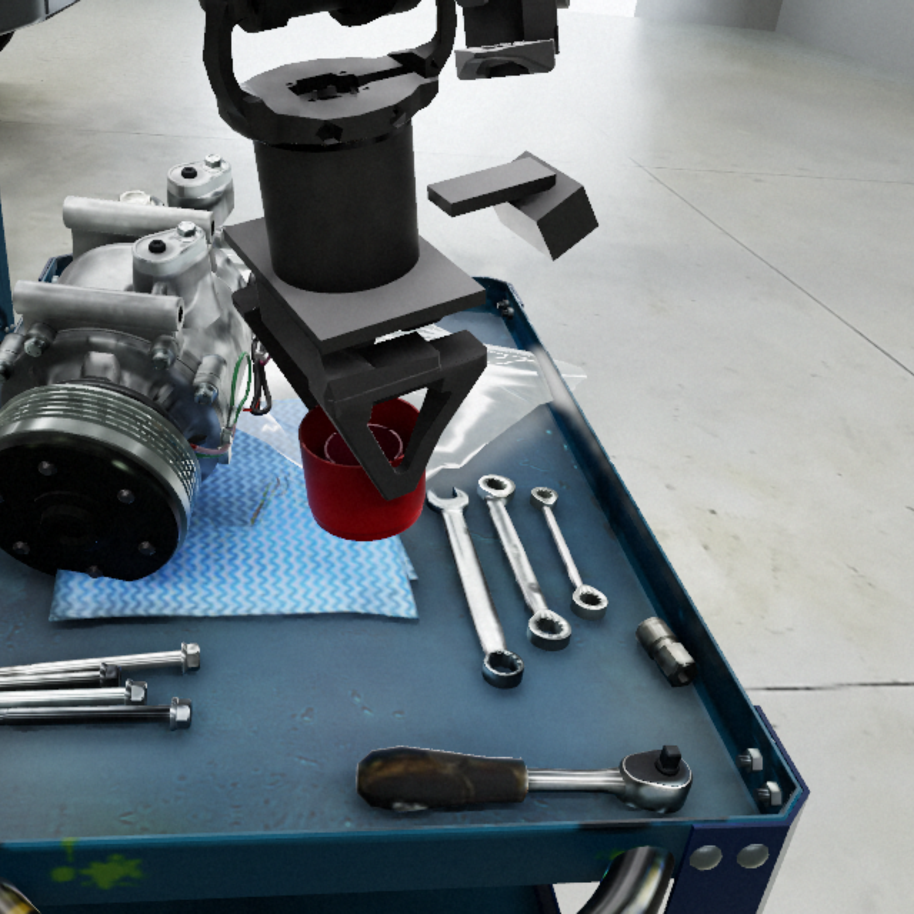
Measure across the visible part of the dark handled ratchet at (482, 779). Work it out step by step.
Actual size ≈ 14.2 cm
Edges: (355, 779), (692, 779)
Size in pixels = 692 − 355 = 337 px
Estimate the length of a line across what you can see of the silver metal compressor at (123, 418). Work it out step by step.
Actual size ≈ 22.4 cm
Edges: (91, 578), (176, 165)
Size in pixels = √((176 − 91)² + (578 − 165)²) = 422 px
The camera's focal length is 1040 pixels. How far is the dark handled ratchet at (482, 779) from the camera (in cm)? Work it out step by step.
Depth = focal length × actual size / size in pixels = 1040 × 14.2 / 337 = 43.8 cm
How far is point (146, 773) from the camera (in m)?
0.430
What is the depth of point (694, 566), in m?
2.005
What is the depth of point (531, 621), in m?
0.533
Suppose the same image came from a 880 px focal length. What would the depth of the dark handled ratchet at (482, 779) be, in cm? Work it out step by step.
Depth = focal length × actual size / size in pixels = 880 × 14.2 / 337 = 37.1 cm
